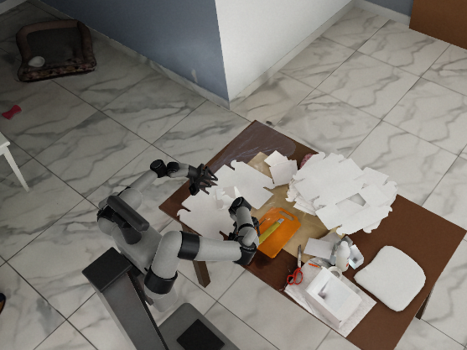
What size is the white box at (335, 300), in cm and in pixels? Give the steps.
Real size ≈ 19.3 cm
Endpoints: (312, 280), (351, 314)
Apparent size = √((351 - 312)² + (314 - 280)²) = 52 px
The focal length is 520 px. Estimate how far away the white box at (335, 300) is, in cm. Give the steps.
Depth = focal length · real size / apparent size = 520 · 19.3 / 52 = 193.0 cm
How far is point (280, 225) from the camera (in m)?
2.330
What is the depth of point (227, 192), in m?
2.466
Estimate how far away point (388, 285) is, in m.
2.091
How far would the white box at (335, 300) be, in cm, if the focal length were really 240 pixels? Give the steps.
Depth = focal length · real size / apparent size = 240 · 19.3 / 52 = 89.1 cm
